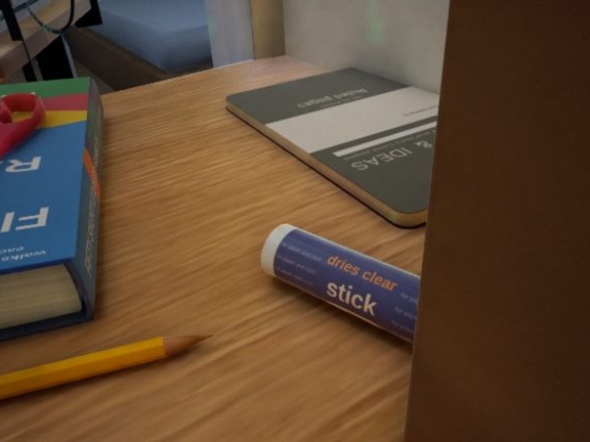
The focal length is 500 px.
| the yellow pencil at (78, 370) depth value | 163mm |
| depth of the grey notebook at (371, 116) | 330mm |
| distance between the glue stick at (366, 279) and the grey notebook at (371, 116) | 184mm |
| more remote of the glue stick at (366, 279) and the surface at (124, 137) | The surface at (124, 137) |
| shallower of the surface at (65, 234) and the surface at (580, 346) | The surface at (580, 346) |
